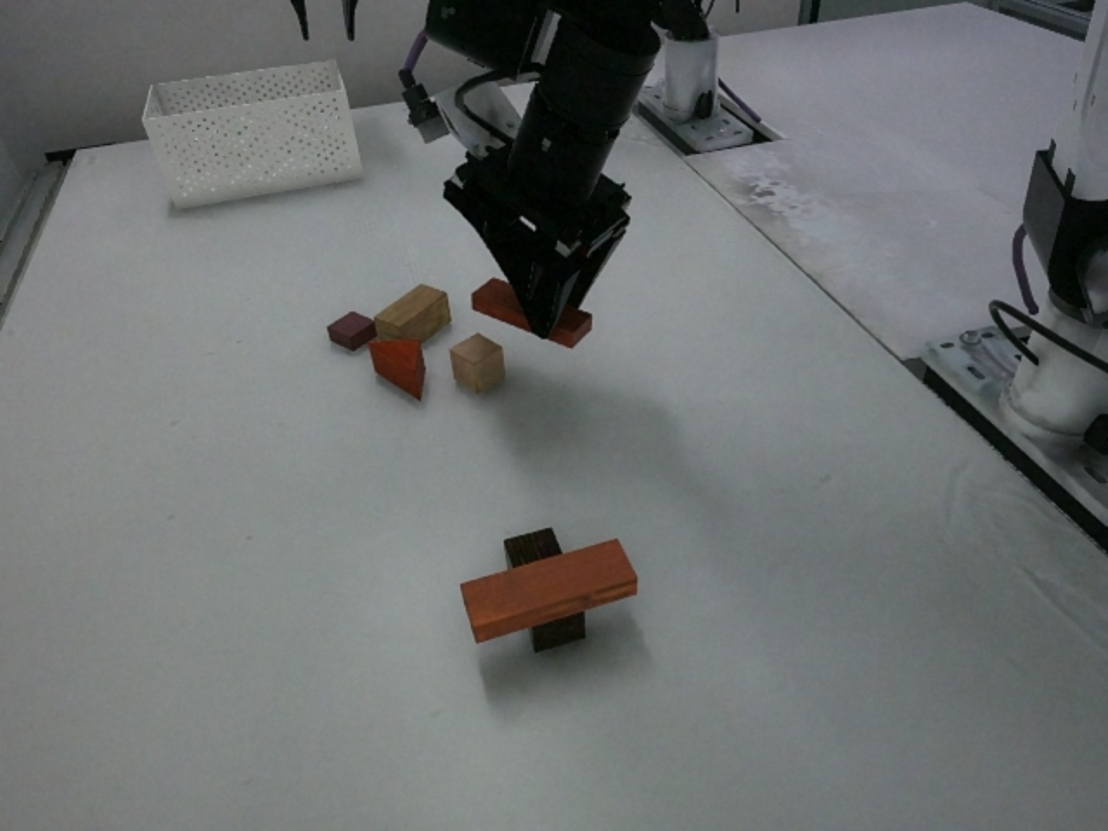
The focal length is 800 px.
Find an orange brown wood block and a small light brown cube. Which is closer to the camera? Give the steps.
Orange brown wood block: pixel (584, 589), depth ≈ 41.1 cm
Small light brown cube: pixel (471, 355), depth ≈ 59.6 cm
Compare the depths: 41.1 < 59.6
Closer: orange brown wood block
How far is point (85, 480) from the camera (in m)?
0.558
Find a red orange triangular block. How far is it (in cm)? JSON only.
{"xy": [405, 364], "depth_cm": 59.2}
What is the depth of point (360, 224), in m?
0.835
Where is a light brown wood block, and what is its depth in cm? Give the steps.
Pixel: (407, 310)
Endpoints: (400, 298), (428, 339)
Size in the image = √((428 − 400)² + (339 − 298)²) = 50 px
Actual size ≈ 4.0 cm
Depth = focal length × actual size ÷ size in the image = 800 × 4.0 ÷ 50 = 64.0 cm
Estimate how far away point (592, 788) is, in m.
0.378
